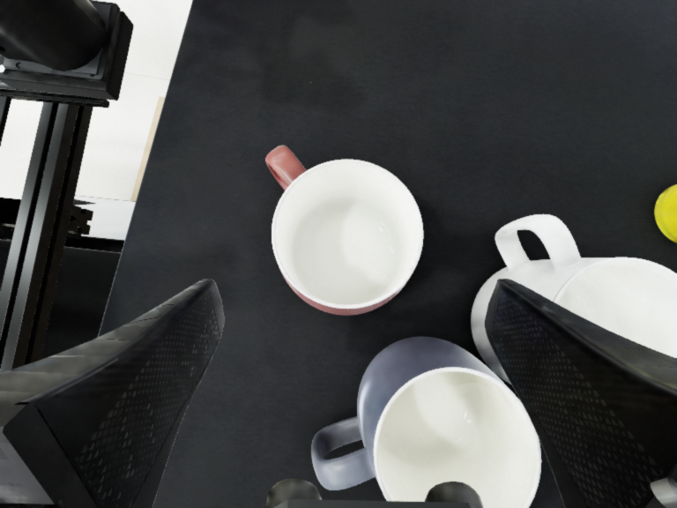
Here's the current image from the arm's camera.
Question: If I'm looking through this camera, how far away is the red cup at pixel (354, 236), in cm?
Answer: ~25.1 cm

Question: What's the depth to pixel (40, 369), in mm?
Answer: ~63 mm

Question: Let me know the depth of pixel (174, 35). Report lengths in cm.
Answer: ~111.3 cm

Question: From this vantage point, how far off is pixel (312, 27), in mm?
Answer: ~278 mm

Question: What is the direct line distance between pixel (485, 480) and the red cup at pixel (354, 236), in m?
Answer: ~0.174 m

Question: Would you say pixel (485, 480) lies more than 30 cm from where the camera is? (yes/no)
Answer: no

